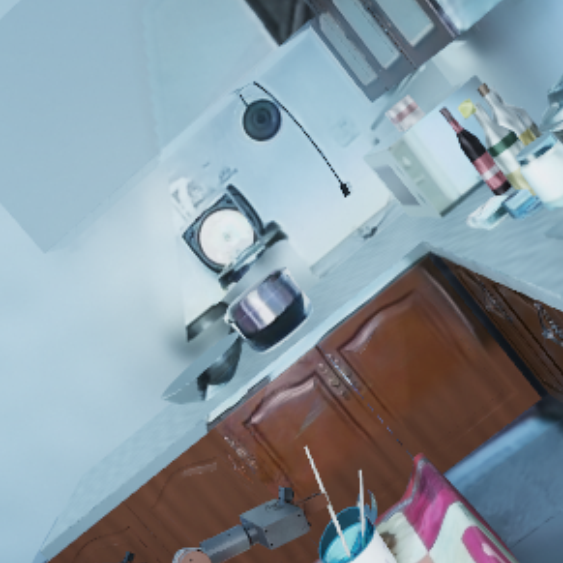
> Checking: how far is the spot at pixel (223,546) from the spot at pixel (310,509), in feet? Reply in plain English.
My estimate is 0.6 feet.
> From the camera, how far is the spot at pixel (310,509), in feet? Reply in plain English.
Roughly 4.5 feet.
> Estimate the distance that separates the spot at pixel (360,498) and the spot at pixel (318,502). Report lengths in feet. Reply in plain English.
I get 0.3 feet.
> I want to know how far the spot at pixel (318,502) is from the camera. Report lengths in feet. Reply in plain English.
4.6 feet, roughly.
